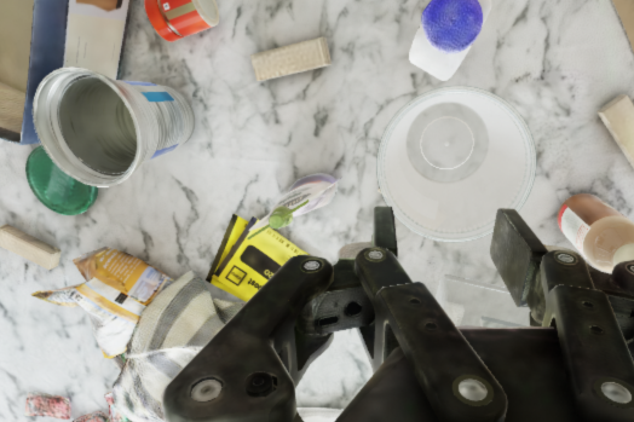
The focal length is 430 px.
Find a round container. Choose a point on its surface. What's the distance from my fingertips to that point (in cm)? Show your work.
Where the fingertips would meet: pixel (440, 226), depth ≈ 17.2 cm
Round container: pixel (139, 129), depth ≈ 35.9 cm
Forward = object depth − fingertip depth = 35.9 − 17.2 = 18.7 cm
Right of the fingertips ≈ -22.1 cm
Down from the fingertips ≈ -8.6 cm
Total distance = √(forward² + right² + down²) = √(18.7² + (-22.1)² + (-8.6)²) = 30.2 cm
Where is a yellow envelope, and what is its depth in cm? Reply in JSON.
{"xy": [234, 225], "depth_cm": 50.8}
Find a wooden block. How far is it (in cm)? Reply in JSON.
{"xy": [7, 233], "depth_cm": 53.7}
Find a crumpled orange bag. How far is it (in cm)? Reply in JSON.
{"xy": [104, 285], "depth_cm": 48.1}
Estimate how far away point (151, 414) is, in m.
0.540
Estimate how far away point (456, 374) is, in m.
0.077
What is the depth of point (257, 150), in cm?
47.5
